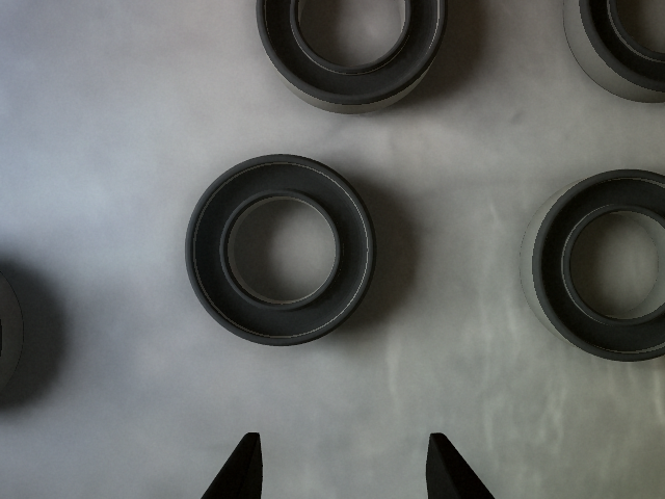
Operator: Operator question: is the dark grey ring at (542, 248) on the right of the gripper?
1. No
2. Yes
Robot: 2. Yes
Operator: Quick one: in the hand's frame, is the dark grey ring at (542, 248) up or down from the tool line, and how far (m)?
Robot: 0.008 m up
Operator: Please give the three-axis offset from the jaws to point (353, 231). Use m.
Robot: 0.005 m to the right, 0.011 m up and 0.095 m forward
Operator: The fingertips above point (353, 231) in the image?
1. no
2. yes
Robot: 1. no
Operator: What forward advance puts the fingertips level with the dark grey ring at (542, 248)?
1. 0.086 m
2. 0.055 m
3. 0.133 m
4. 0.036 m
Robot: 1. 0.086 m
